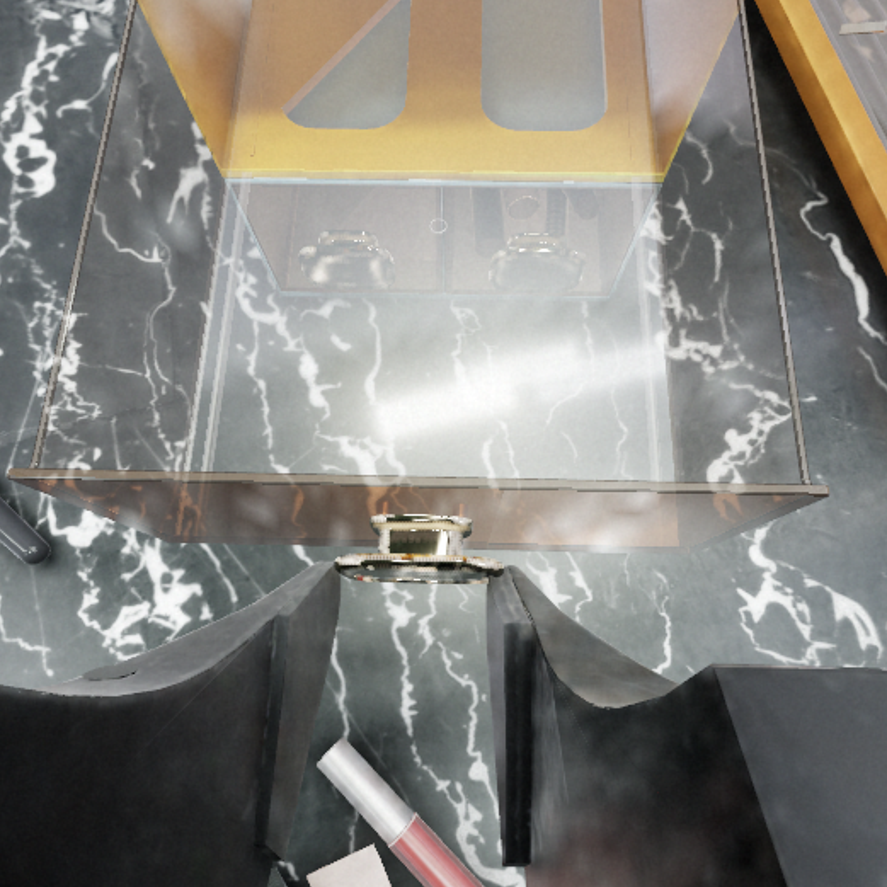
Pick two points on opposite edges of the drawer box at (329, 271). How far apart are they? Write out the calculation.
Physical size: about 16.3 cm
Edge pixels: (71, 271), (781, 271)
Size in the image = 781 - 71 = 710 px
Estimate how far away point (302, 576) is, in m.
0.131
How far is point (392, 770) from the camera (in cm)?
23.3
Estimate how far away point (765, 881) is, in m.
0.029
